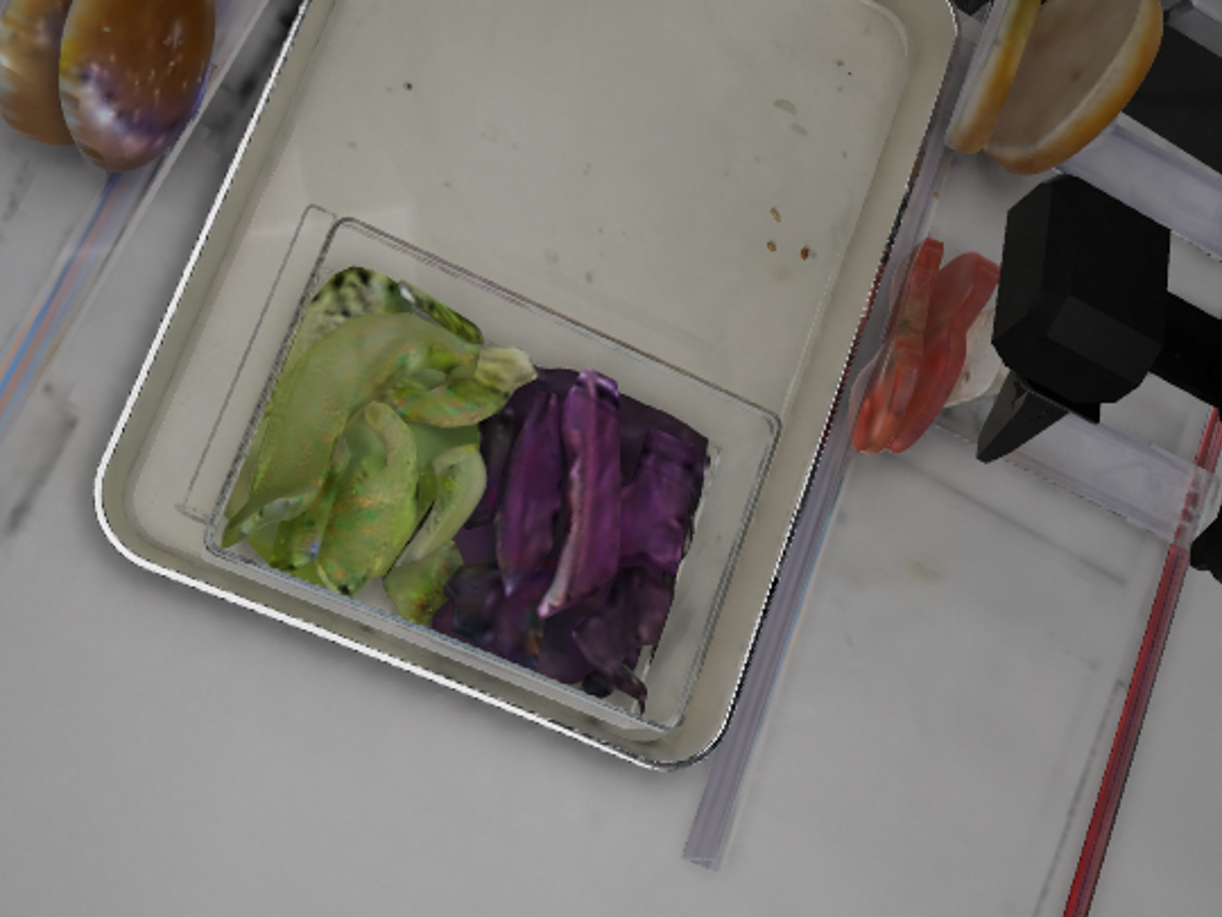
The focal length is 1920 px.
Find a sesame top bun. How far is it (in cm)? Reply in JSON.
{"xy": [150, 75], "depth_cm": 66.8}
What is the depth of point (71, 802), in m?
0.69
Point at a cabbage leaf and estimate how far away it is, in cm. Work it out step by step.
Location: (594, 406)
Edge pixels: (575, 604), (604, 375)
Apparent span = √((604 − 575)² + (604 − 375)²) = 231 px
Actual span ≈ 9.0 cm
Distance from the camera = focal length × actual span ÷ apparent span = 1920 × 9.0 ÷ 231 = 74.8 cm
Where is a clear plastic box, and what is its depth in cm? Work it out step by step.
Location: (682, 655)
Edge pixels: (416, 644), (551, 308)
Apparent span = √((551 − 416)² + (644 − 308)²) = 362 px
Actual span ≈ 13.7 cm
Distance from the camera = focal length × actual span ÷ apparent span = 1920 × 13.7 ÷ 362 = 72.7 cm
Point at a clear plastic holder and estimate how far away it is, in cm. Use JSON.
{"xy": [1055, 456], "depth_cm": 83.6}
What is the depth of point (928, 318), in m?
0.81
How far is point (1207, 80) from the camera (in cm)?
182.9
